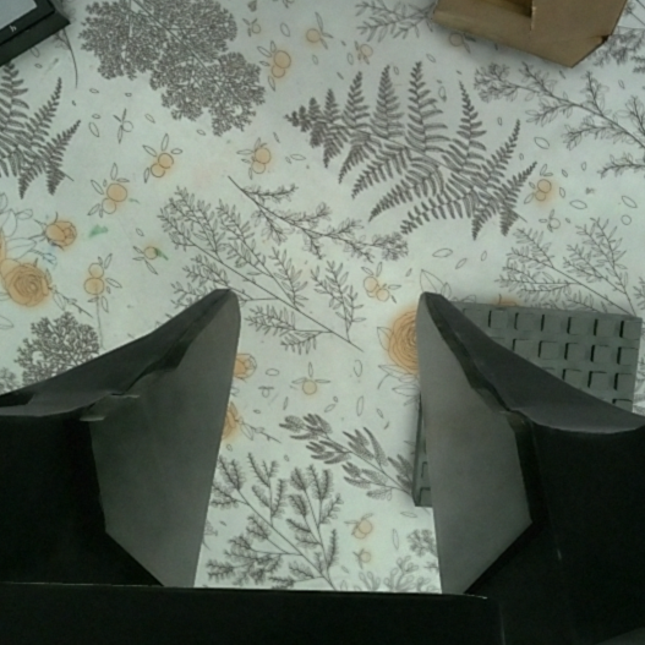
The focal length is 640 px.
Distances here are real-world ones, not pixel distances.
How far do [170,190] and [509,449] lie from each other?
0.365 meters

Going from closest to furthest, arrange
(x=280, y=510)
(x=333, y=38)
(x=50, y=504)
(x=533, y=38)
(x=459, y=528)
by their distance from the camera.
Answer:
(x=50, y=504), (x=459, y=528), (x=533, y=38), (x=333, y=38), (x=280, y=510)

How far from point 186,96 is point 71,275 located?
0.444 ft

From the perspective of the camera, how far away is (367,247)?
40.6 cm

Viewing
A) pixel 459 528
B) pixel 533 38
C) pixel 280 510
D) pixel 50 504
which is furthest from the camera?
pixel 280 510

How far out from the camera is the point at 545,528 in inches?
2.67

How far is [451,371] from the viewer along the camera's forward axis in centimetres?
10.9

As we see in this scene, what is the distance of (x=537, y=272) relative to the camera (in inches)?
15.93

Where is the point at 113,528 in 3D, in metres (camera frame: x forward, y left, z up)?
(0.079, 0.025, -0.025)

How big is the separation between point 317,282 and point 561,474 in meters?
0.350

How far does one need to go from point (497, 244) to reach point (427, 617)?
395 mm

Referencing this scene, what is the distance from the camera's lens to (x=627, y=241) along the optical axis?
401 mm

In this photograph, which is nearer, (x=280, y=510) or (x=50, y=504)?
(x=50, y=504)

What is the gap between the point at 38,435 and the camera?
2.52 inches

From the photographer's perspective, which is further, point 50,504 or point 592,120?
point 592,120

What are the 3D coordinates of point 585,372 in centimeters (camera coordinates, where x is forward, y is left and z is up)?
(39.0, -16.1, -3.1)

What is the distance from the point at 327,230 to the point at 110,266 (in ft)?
0.459

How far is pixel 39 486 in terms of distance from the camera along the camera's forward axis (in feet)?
0.213

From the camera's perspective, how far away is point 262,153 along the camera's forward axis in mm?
402

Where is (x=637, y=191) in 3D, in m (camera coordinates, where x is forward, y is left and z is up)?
(0.397, -0.199, 0.083)

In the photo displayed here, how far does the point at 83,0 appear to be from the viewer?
15.54 inches

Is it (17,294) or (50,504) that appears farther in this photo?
(17,294)

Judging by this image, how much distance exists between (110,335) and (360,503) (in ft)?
0.640
